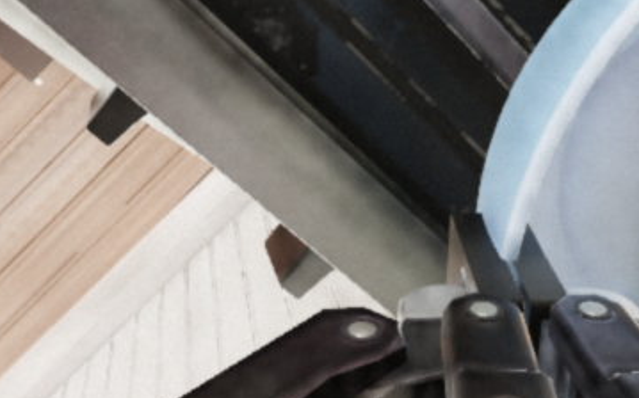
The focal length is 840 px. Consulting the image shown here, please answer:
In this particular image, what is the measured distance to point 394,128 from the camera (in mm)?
267

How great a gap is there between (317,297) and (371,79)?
20.47 inches

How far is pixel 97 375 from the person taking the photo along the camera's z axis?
105.6cm

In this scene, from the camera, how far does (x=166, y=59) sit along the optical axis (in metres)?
0.21

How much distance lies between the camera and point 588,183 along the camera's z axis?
0.698ft

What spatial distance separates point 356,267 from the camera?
24.6cm

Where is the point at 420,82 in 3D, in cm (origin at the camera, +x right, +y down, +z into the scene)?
(3.3, -3.8, 27.3)

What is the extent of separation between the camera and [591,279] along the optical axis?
224 millimetres

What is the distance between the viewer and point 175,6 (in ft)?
0.68

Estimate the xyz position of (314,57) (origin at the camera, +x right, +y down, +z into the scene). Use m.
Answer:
(-0.002, -0.043, 0.254)

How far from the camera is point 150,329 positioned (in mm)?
1029

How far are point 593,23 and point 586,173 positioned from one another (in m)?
0.08

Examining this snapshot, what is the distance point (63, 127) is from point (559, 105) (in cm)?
109.8

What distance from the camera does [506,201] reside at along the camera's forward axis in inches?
5.76

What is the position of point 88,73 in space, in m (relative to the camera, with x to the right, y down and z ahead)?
(-0.101, -0.055, 0.371)
